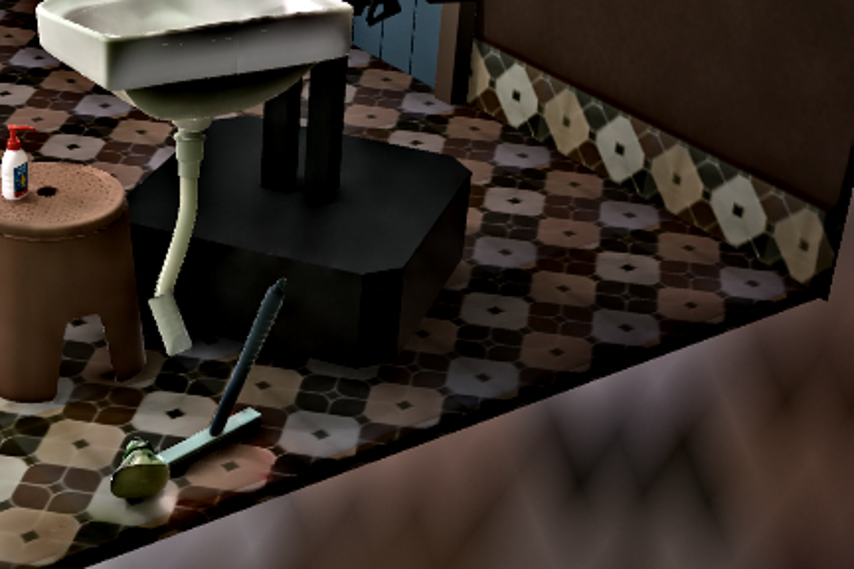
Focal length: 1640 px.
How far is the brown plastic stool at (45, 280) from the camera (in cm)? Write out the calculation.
True size ≈ 43.0 cm
Edge pixels: (32, 162), (57, 381)
Size in the image = sqrt((57 - 32)^2 + (381 - 162)^2) = 220 px
Depth = focal length * true size / size in the image = 1640 * 43.0 / 220 = 320.5 cm
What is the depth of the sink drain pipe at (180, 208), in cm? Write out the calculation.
True size ≈ 25.9 cm
Edge pixels: (170, 292), (190, 130)
Size in the image = sqrt((190 - 170)^2 + (292 - 130)^2) = 163 px
Depth = focal length * true size / size in the image = 1640 * 25.9 / 163 = 260.6 cm
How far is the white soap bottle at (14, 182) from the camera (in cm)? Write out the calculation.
True size ≈ 8.9 cm
Edge pixels: (14, 152), (14, 199)
Size in the image = 199 - 152 = 47 px
Depth = focal length * true size / size in the image = 1640 * 8.9 / 47 = 310.6 cm
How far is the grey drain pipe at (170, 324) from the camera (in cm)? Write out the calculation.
True size ≈ 9.3 cm
Edge pixels: (159, 296), (181, 351)
Size in the image = sqrt((181 - 159)^2 + (351 - 296)^2) = 59 px
Depth = focal length * true size / size in the image = 1640 * 9.3 / 59 = 258.5 cm
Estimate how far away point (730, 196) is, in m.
3.79
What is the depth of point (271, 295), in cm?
268.3
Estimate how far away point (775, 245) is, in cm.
371.2
